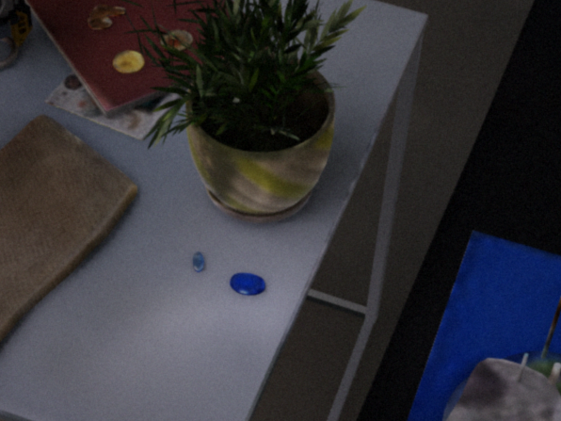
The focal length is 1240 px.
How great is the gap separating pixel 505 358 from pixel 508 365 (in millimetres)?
46

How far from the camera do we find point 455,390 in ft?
4.605

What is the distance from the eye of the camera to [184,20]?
56.83 inches

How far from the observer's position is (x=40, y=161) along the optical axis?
159.3cm

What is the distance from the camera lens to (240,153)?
1436 mm

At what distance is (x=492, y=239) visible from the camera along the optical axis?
1552mm

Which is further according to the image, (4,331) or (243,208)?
(243,208)

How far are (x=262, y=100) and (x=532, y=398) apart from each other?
44.7 centimetres

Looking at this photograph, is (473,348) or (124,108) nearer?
(473,348)

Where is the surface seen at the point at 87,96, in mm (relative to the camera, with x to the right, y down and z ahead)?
(-264, -156, 1700)

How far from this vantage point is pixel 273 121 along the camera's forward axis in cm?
149.3

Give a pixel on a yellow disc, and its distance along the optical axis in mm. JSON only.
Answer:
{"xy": [133, 65], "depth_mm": 1718}

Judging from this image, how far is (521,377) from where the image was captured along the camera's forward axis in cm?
137.4

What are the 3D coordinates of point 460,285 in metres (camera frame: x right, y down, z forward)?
(0.218, 0.091, 1.504)

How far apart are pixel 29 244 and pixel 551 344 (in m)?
0.635

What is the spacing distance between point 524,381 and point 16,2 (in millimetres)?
813

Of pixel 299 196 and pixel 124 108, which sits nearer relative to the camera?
pixel 299 196

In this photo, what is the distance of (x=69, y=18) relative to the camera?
70.25 inches
